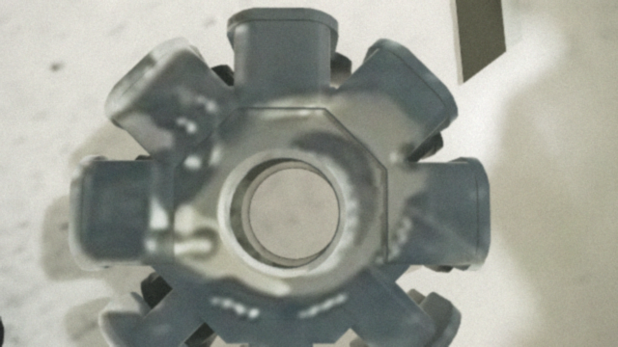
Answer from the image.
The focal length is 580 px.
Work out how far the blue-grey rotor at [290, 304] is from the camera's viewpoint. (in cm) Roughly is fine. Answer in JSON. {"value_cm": 11}
